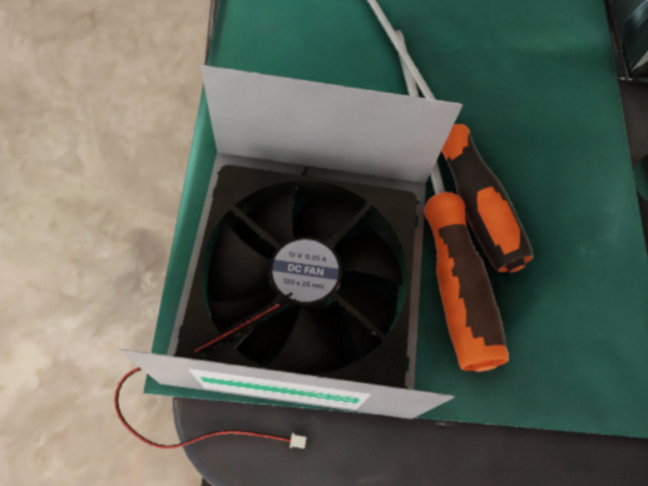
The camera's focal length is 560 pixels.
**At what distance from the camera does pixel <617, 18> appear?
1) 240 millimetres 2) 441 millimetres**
2)

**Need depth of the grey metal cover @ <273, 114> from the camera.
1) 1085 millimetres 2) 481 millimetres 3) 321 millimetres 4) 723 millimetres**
3)

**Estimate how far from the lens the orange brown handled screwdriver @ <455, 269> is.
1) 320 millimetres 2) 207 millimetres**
1)

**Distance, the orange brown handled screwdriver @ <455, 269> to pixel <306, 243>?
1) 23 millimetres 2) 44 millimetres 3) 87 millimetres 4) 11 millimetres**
3)

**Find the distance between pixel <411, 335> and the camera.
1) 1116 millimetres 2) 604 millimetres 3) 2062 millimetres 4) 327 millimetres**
4)

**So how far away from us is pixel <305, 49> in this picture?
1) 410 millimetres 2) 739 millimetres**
1)

